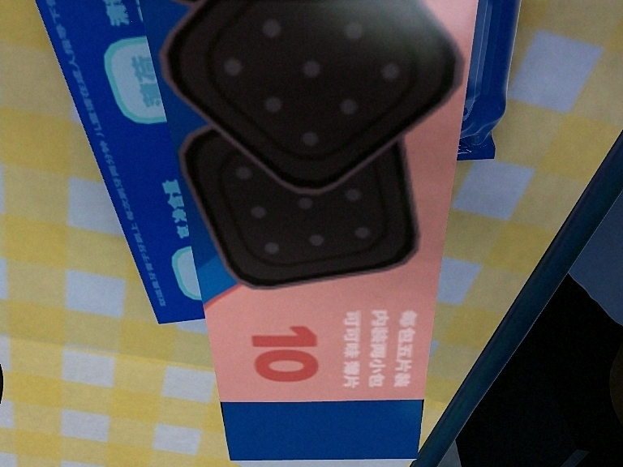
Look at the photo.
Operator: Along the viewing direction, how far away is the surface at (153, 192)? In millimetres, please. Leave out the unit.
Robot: 213
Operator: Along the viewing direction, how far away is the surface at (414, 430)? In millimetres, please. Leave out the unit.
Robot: 150
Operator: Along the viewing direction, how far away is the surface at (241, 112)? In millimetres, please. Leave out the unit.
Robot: 99
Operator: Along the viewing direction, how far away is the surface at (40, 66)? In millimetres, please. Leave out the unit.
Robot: 230
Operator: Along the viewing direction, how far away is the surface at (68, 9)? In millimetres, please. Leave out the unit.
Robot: 174
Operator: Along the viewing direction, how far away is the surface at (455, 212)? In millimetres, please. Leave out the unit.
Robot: 274
